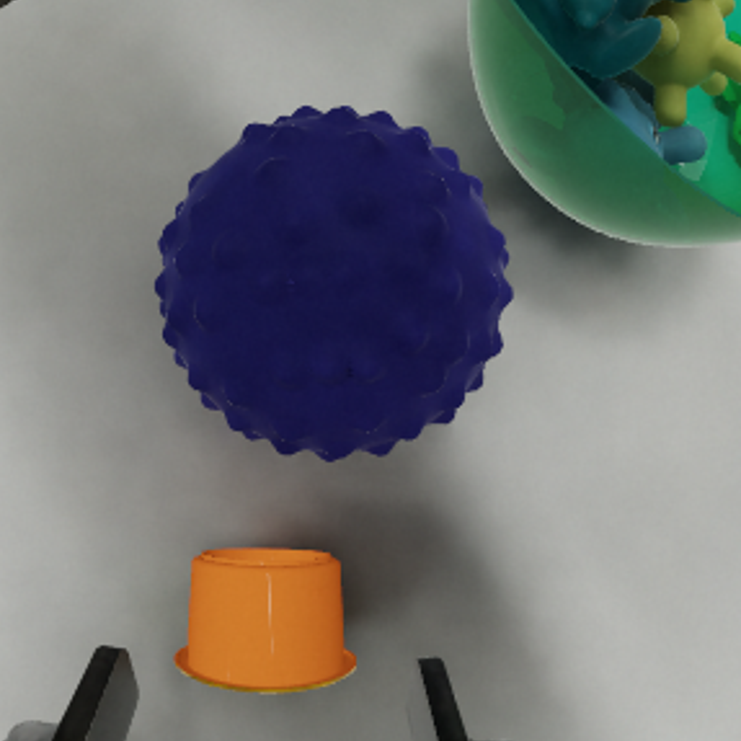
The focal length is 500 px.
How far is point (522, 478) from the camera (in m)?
0.154
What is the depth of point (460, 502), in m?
0.152
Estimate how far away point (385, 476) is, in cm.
15.4
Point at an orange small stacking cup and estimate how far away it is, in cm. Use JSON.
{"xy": [251, 620], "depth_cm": 10.4}
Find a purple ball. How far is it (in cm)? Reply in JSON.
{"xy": [380, 293], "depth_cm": 8.2}
